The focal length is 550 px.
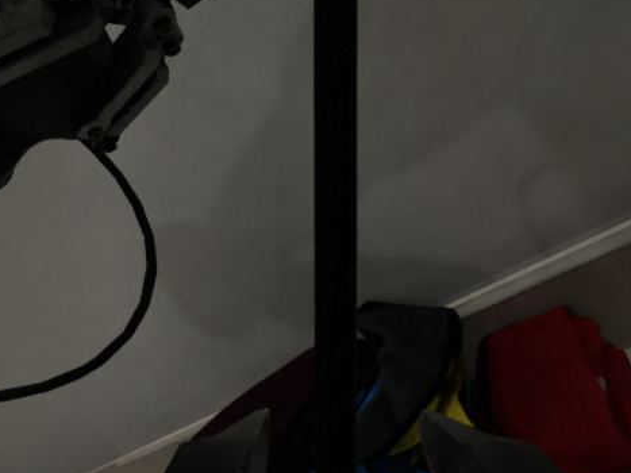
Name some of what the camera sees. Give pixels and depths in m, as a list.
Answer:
- black rod (342, 314): 0.130 m

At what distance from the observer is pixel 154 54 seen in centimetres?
15.7

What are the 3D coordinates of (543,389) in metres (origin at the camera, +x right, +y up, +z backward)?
(0.181, -0.121, -0.440)

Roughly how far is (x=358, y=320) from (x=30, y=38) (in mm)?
514

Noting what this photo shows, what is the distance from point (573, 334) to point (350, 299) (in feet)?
1.30

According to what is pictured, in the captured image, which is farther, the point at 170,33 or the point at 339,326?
the point at 170,33

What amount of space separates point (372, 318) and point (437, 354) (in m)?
0.13

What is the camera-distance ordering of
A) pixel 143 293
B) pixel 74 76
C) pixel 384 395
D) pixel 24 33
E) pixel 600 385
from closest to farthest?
pixel 24 33
pixel 74 76
pixel 143 293
pixel 600 385
pixel 384 395

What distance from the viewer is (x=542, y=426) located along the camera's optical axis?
41.8cm

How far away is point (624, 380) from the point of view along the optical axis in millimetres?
411

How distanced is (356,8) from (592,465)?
373mm

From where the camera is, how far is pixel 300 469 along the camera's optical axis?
519 mm

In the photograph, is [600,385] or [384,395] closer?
[600,385]

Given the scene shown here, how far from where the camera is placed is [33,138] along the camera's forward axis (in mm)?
174

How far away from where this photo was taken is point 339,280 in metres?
0.13

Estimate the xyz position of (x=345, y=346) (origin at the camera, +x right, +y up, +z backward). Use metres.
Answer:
(0.007, -0.026, -0.131)

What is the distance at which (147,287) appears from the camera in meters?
0.32

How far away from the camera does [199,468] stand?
0.271 ft
